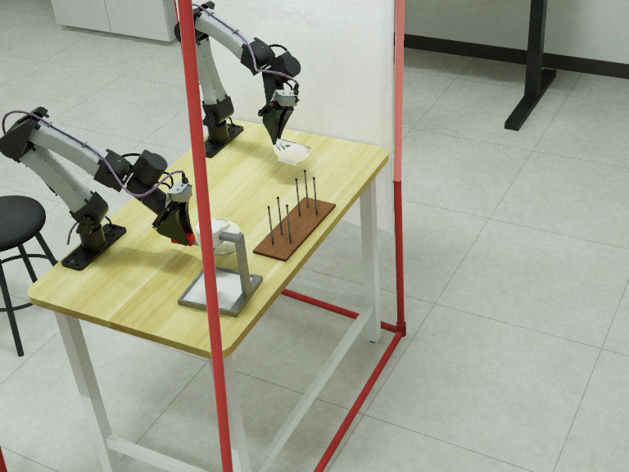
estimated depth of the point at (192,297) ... 2.17 m.
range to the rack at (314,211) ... 2.44 m.
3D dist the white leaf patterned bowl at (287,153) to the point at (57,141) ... 0.65 m.
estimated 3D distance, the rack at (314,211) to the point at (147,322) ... 0.58 m.
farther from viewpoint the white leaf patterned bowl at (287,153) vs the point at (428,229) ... The point at (428,229).
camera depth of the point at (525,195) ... 3.79 m.
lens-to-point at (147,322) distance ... 2.12 m.
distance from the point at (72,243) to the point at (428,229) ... 1.49 m.
